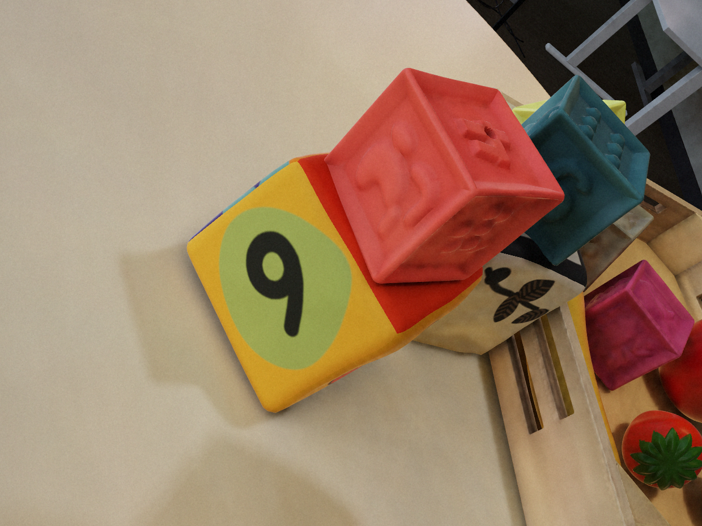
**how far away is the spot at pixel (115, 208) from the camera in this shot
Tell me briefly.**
Somewhere near 30.5 centimetres.

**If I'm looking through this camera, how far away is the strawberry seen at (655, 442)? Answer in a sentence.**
The depth is 40.9 centimetres.

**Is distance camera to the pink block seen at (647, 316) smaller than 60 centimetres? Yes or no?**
Yes

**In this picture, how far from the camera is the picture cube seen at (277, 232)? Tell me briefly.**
Roughly 26.8 centimetres from the viewpoint.

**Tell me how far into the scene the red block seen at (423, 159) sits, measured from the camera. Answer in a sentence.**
It's 23.6 centimetres away.

